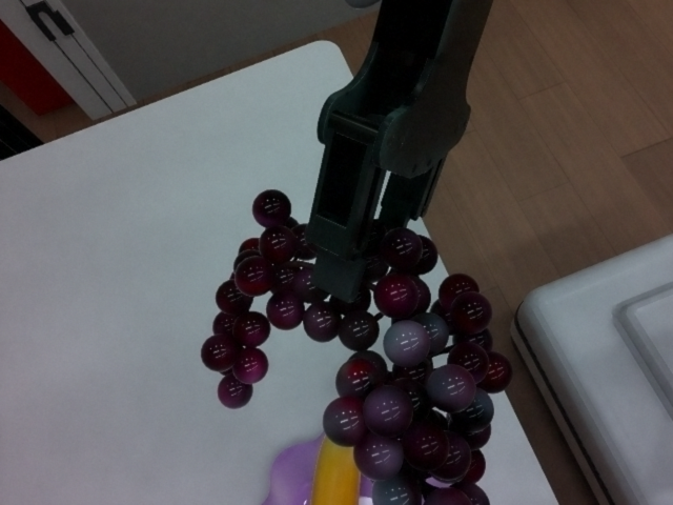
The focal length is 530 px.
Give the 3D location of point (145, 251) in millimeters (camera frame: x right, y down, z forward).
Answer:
(-235, -1, 657)

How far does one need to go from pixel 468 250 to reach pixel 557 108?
1.664 ft

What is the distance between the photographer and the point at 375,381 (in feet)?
0.68

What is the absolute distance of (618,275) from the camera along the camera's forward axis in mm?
986

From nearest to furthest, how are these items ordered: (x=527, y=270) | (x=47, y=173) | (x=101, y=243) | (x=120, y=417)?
1. (x=120, y=417)
2. (x=101, y=243)
3. (x=47, y=173)
4. (x=527, y=270)

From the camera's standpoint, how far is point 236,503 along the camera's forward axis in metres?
0.53

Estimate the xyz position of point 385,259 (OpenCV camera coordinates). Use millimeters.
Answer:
(20, 3, 223)

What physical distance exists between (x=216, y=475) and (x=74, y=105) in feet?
5.24

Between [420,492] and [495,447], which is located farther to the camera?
[495,447]

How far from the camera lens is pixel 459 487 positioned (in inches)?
8.15

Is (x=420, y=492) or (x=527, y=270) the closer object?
(x=420, y=492)

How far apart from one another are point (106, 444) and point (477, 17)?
561mm

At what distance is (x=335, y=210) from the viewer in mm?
201

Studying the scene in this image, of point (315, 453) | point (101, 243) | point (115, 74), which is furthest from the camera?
point (115, 74)

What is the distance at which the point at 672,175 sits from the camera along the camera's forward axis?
1.39 meters

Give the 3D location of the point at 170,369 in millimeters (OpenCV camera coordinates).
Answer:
(-184, 130, 594)

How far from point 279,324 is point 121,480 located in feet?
1.40

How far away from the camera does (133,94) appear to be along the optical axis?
1.70 m

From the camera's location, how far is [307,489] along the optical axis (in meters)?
0.47

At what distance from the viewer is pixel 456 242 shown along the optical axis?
1.40 metres

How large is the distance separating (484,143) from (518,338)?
0.61 meters

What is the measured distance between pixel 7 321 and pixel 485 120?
129.0 centimetres

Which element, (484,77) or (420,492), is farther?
(484,77)
